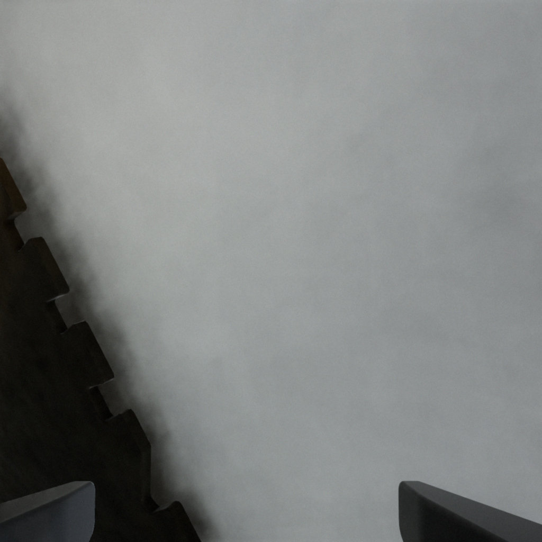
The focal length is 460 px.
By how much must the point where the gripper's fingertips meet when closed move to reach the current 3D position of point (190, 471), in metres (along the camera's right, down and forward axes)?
(-0.042, 0.066, 0.170)

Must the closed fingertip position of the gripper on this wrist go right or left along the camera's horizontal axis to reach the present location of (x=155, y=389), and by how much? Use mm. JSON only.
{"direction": "left", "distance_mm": 63}

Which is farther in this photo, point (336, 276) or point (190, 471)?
point (190, 471)

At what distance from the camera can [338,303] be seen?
0.598 ft

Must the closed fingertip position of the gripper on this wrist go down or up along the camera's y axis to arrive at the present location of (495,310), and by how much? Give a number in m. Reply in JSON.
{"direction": "up", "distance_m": 0.038}

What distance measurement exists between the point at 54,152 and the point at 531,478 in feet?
0.979

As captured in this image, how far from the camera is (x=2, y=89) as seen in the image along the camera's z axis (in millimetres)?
316

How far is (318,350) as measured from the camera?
0.193m

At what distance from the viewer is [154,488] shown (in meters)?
0.297

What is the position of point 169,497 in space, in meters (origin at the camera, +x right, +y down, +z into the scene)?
(-0.064, 0.142, 0.288)

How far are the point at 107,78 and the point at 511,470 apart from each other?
25.3cm

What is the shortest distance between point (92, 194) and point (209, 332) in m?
0.115

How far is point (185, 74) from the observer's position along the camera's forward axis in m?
0.208

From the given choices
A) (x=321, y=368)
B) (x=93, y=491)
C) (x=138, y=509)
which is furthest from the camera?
(x=138, y=509)

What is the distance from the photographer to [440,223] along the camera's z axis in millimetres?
152

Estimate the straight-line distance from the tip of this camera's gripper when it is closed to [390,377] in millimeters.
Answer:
92

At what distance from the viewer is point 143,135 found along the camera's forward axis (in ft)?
0.770

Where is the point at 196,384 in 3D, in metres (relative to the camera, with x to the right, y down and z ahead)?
(-0.041, 0.061, 0.249)

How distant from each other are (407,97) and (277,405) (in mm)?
142

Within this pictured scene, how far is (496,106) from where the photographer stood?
135mm

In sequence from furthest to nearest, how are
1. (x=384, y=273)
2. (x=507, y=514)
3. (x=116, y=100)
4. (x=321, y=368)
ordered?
(x=116, y=100) > (x=321, y=368) > (x=384, y=273) > (x=507, y=514)

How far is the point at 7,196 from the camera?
0.896ft

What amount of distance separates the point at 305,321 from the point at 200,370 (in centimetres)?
7.9

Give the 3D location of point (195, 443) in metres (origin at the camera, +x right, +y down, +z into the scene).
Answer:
(-0.043, 0.097, 0.260)

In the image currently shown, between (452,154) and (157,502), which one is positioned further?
(157,502)

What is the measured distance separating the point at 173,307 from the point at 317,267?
0.317 feet
